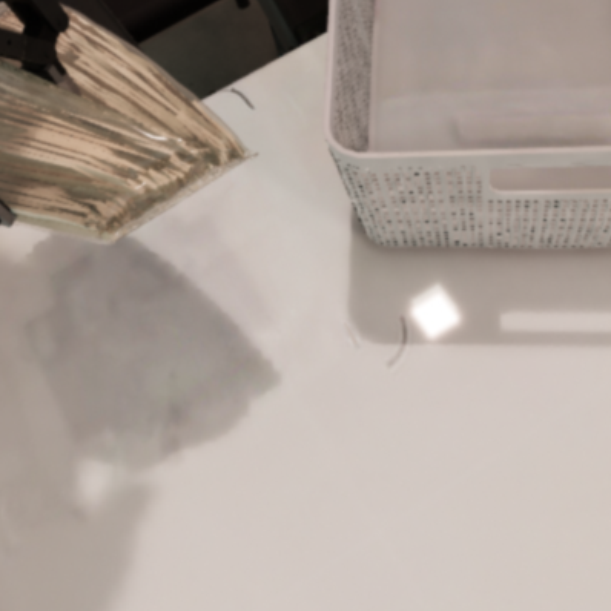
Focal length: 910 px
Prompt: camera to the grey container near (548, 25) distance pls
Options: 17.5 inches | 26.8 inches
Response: 26.8 inches

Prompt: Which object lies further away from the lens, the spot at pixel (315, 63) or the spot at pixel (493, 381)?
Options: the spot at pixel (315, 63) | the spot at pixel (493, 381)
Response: the spot at pixel (315, 63)

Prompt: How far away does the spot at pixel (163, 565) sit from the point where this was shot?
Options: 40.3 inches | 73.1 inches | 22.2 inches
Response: 22.2 inches

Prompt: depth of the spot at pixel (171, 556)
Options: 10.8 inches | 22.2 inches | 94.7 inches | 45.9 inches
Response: 22.2 inches

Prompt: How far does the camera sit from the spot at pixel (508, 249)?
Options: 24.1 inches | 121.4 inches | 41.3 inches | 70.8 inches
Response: 24.1 inches

